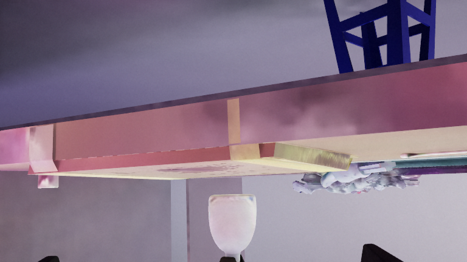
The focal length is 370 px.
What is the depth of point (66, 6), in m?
1.675
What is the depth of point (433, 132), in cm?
16.4
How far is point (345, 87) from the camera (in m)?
0.166
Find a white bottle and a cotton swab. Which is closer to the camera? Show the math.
White bottle: at (238, 214), depth ≈ 36.9 cm
Cotton swab: at (410, 155), depth ≈ 30.1 cm
Compare the depths: 30.1 < 36.9
Closer: cotton swab
